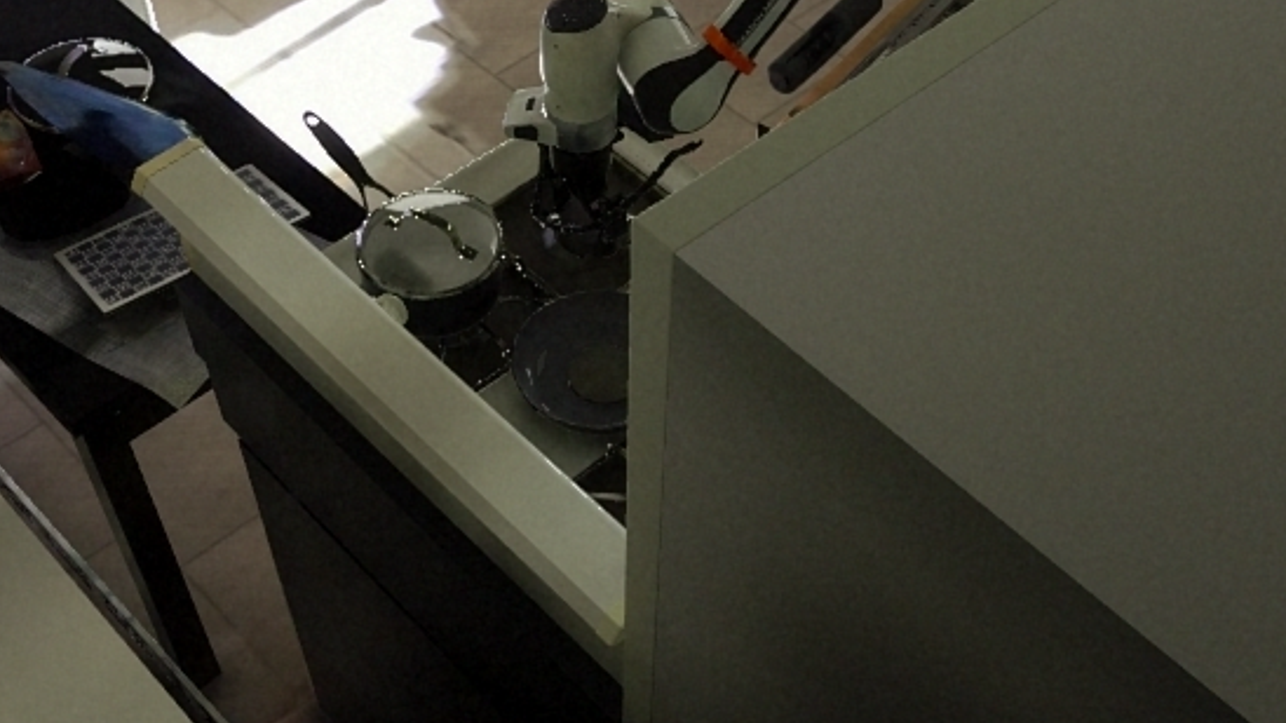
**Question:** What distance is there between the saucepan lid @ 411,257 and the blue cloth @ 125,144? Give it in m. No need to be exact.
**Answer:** In the real scene, the saucepan lid @ 411,257 and the blue cloth @ 125,144 are separated by 0.7 m, point to point.

